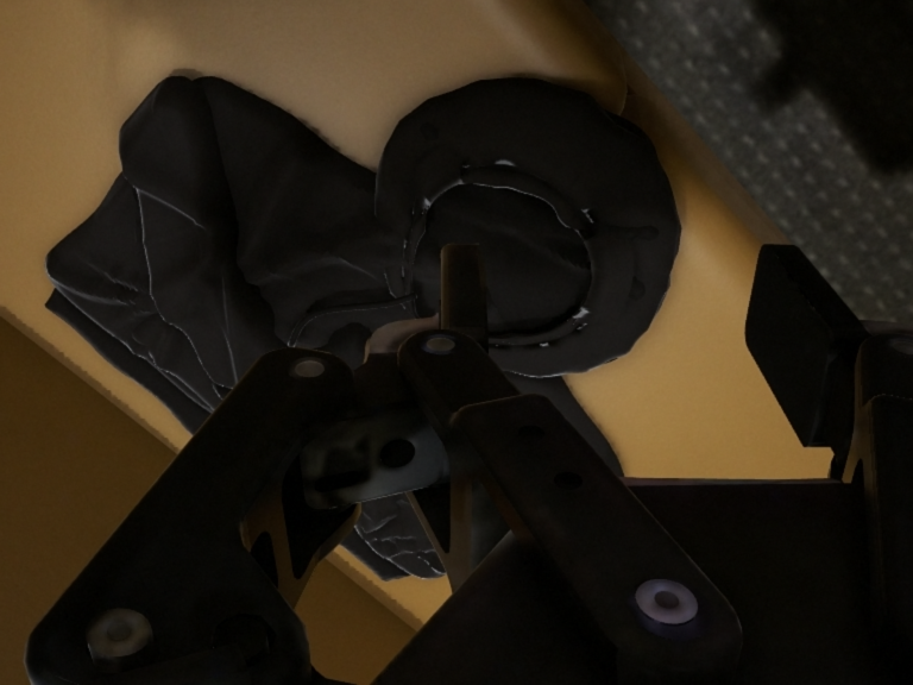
My fingers vs pixel (x=438, y=8): how far apart, left to right? No need to be exact.
Answer:
Something like 5 cm left.
How far is pixel (x=457, y=56) displaced sideways from the gripper fingers? No need to be exact.
Answer:
Around 3 cm left.
For alignment with pixel (x=371, y=224), is a left correction of the hand required? Return a boolean.
Answer:
true
Forward distance along the gripper's axis, fingertips to pixel (x=457, y=56)? No need to be exact.
Answer:
About 40 cm.
Pixel (x=438, y=8): still ahead of the fingertips after they advance 17 cm in the direction they face? Return a boolean.
Answer:
true
